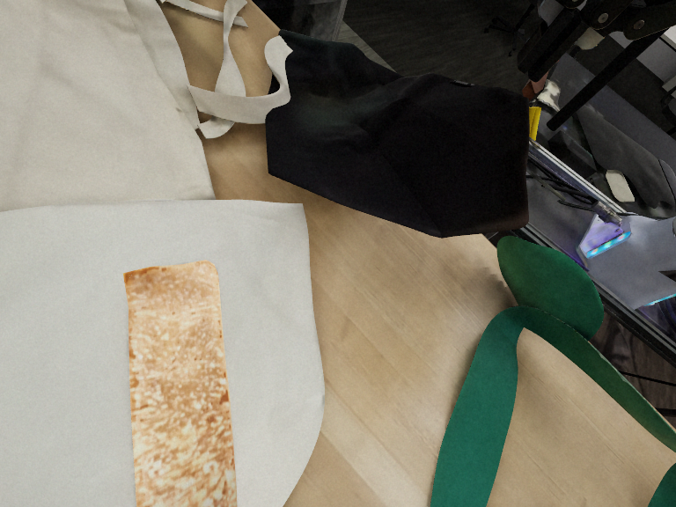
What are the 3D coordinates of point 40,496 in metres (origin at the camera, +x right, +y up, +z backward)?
(-0.128, -0.106, -0.151)

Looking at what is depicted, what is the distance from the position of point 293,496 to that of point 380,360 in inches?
4.53

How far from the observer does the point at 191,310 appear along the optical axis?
19.9 cm

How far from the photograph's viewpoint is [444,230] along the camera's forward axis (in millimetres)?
194

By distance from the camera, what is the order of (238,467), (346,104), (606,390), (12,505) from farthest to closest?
(346,104), (606,390), (238,467), (12,505)

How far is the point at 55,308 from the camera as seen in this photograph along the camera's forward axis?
0.172 meters

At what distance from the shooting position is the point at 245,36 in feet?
1.368

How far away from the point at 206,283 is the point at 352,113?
244 mm

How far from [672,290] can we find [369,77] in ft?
2.002

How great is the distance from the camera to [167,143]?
28.5 centimetres

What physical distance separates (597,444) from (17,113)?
56.4cm

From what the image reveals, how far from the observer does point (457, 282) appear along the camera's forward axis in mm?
337

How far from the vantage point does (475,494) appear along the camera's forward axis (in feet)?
0.790

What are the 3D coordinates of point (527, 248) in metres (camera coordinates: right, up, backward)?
(0.178, 0.005, -0.273)

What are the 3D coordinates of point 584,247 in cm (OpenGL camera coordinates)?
(48.3, 1.2, -56.2)

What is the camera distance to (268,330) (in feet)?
0.741

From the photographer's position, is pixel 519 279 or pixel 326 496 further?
pixel 519 279

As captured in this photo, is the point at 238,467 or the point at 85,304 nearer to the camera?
the point at 85,304

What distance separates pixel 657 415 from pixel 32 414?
39.8 cm

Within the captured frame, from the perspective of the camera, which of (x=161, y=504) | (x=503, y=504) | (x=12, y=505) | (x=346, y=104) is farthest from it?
(x=346, y=104)

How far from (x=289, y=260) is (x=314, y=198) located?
0.113m

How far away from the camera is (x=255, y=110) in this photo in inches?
12.76

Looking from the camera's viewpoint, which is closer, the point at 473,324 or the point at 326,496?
the point at 326,496
